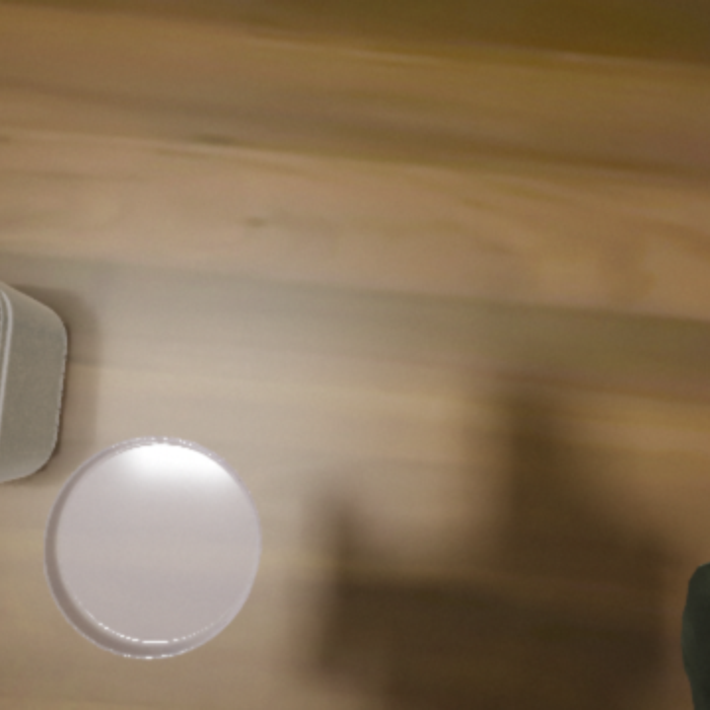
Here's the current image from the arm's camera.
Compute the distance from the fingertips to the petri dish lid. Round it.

roughly 9 in

